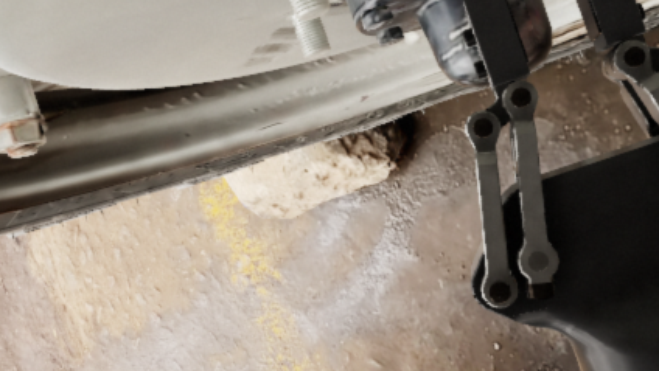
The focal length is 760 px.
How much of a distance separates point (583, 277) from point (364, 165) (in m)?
0.547

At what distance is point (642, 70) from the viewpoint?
203mm

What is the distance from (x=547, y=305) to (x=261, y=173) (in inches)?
22.71

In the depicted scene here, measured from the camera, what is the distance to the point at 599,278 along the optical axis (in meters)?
0.208

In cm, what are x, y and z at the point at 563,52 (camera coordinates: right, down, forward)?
(19.1, -10.9, 61.3)

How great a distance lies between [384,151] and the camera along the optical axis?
2.453 feet

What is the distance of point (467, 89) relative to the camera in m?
0.638

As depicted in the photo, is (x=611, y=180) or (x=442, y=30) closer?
(x=611, y=180)

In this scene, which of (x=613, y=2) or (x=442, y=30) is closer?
(x=613, y=2)

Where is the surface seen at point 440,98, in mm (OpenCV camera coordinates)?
(94, -74, 641)

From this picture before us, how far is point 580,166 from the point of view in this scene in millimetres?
209

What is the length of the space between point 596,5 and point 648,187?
5.2 cm

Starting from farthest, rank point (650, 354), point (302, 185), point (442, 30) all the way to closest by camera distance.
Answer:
point (302, 185) → point (442, 30) → point (650, 354)

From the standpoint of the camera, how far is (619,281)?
20.8 cm

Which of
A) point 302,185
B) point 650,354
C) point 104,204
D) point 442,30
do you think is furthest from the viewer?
point 302,185

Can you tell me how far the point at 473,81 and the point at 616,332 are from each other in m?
0.117

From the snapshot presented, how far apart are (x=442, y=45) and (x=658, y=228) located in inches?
4.42

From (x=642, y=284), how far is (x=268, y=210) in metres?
0.620

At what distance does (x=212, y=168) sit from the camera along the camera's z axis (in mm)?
600

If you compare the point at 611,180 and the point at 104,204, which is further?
the point at 104,204

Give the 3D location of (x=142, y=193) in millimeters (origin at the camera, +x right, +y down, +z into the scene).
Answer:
(-140, 6, 576)

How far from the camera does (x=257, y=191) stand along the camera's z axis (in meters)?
0.791

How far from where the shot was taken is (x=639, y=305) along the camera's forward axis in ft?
0.671
